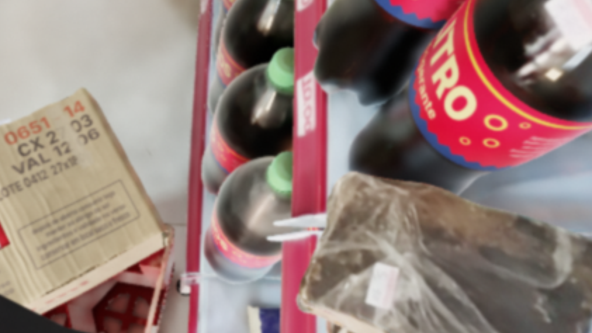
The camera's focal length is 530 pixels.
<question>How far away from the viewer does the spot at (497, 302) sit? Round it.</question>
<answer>That's 11 in.</answer>
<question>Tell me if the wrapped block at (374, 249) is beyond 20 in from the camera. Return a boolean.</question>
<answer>false</answer>
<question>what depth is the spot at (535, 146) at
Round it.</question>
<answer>10 in, roughly.</answer>
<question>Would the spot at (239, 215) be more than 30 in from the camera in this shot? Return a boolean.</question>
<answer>false</answer>
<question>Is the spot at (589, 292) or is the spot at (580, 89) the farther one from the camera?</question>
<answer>The farther one is the spot at (589, 292).</answer>
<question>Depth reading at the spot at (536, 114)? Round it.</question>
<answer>Approximately 9 in.</answer>
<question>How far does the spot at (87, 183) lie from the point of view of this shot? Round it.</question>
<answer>The camera is 18 in from the spot at (87, 183).</answer>
